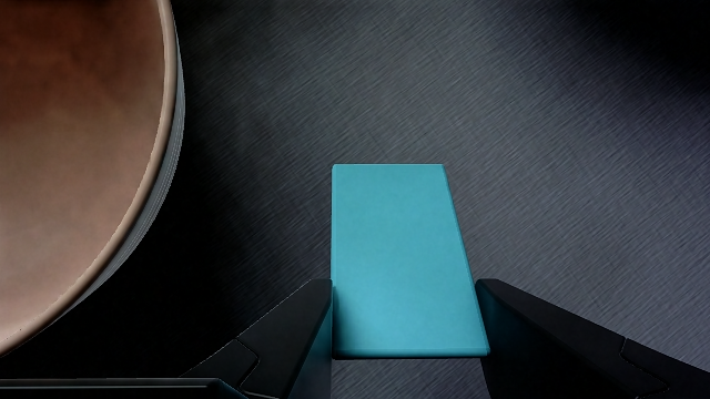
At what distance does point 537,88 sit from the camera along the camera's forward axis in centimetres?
21.5

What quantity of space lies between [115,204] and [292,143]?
0.064m

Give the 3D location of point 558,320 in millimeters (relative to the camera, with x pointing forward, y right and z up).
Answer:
(85, 31, -18)

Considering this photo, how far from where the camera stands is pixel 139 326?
0.659 ft

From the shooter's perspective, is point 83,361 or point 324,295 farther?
point 83,361

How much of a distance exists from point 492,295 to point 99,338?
15.5cm

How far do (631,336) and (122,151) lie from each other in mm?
192

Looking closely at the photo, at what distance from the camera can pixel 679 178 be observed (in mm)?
213

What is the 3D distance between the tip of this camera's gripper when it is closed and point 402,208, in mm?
25

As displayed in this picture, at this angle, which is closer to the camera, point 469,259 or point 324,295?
point 324,295

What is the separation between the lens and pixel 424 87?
213mm

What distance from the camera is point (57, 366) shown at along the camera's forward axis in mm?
199

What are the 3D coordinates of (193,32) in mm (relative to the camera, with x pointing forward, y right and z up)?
(213, -60, 62)

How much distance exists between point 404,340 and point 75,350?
5.83 inches

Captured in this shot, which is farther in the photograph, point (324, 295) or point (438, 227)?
point (438, 227)

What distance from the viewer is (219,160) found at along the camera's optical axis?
0.208 meters

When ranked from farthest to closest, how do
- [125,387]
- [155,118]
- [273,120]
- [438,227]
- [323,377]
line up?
[273,120] → [155,118] → [438,227] → [323,377] → [125,387]

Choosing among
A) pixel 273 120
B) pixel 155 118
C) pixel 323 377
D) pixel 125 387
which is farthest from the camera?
pixel 273 120

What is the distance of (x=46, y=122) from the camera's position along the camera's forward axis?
201 millimetres

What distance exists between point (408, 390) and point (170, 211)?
0.351 feet

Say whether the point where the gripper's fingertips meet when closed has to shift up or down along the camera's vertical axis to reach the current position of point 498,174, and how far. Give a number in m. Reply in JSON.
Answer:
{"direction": "up", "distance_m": 0.030}

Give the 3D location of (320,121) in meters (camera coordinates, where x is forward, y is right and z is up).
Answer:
(0.211, -0.013, 0.029)

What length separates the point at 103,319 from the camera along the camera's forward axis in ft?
0.659

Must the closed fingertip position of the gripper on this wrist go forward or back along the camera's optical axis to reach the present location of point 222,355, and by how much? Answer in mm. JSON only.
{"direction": "back", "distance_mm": 42}

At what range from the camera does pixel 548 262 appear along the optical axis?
208mm

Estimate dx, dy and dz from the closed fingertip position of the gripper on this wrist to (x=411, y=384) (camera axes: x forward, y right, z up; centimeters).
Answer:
(8.9, 1.2, -4.5)
